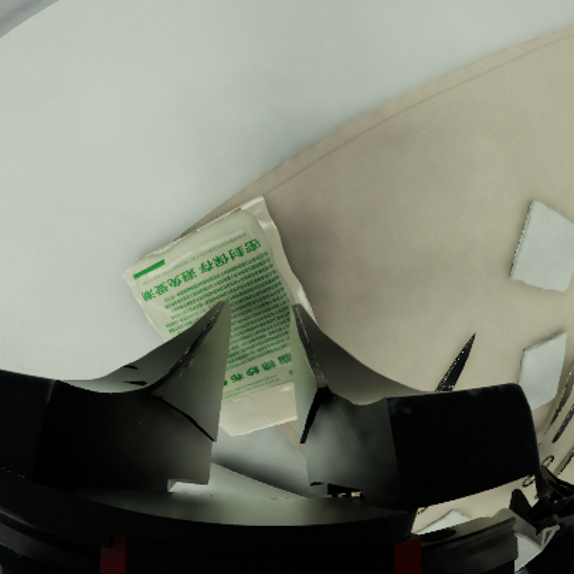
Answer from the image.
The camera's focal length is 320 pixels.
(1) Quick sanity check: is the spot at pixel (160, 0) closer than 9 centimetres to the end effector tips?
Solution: No.
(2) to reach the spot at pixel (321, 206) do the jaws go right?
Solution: Yes.
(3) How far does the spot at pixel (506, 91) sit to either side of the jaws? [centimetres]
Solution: Right: 15.0 centimetres.
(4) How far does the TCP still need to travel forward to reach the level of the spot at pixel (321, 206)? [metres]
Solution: About 0.051 metres.
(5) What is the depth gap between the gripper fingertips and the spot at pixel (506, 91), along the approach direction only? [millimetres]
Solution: About 98 millimetres.
